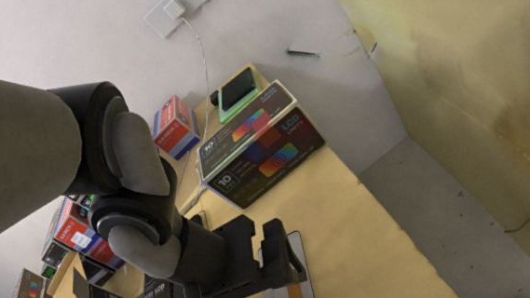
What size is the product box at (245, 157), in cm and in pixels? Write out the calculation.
Real size ≈ 18.1 cm
Opposite edges: (208, 188), (304, 109)
Size in pixels = √((304 − 208)² + (188 − 109)²) = 124 px
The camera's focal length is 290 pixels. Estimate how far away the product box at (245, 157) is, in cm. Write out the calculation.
Depth = focal length × real size ÷ size in pixels = 290 × 18.1 ÷ 124 = 42.3 cm
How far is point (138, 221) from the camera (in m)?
0.149
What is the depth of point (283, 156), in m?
0.432
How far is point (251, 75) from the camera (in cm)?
68.3
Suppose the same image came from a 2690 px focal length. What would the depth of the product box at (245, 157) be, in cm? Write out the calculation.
Depth = focal length × real size ÷ size in pixels = 2690 × 18.1 ÷ 124 = 392.7 cm
